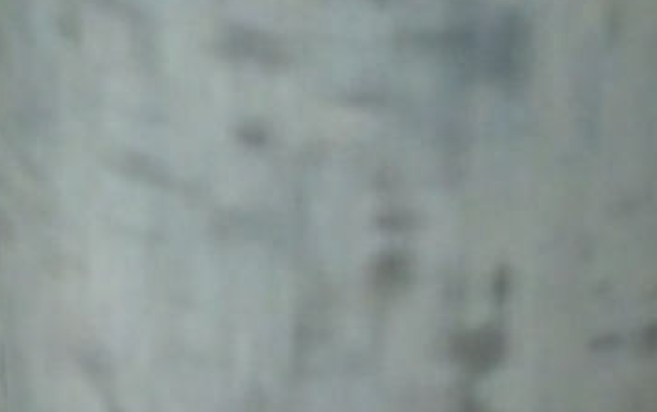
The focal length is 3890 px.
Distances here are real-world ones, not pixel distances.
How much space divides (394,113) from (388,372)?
40 mm

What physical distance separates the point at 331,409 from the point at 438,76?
0.173ft

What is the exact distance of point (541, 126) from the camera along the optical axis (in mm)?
494

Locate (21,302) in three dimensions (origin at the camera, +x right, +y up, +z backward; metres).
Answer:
(-0.042, -0.013, -0.529)

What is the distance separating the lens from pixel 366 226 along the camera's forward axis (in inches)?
19.59

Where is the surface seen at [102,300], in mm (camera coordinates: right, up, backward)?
(-30, -12, -515)

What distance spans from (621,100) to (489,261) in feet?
0.090

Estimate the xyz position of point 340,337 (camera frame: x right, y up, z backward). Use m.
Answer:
(0.002, -0.017, -0.507)

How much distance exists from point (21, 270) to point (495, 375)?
6.6cm

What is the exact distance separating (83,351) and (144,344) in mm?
11

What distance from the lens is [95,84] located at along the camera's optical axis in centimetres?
49.7

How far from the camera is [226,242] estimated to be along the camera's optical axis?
19.75 inches

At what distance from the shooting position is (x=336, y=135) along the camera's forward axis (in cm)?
49.0

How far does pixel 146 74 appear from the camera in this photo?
49.2 centimetres

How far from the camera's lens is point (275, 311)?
50.6 cm

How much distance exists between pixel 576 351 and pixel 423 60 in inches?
2.08

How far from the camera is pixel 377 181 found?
494mm

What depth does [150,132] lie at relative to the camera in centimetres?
49.6
